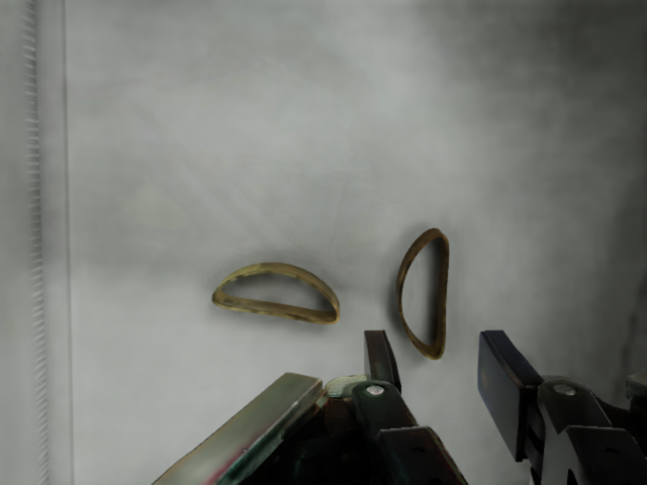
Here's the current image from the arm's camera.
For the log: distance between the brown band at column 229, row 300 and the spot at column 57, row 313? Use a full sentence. The straight-line distance between the brown band at column 229, row 300 and the spot at column 57, row 313 is 78 mm.
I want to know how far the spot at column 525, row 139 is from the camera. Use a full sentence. In this image, the depth of the spot at column 525, row 139 is roughly 204 mm.
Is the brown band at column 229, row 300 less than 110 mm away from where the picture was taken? No.
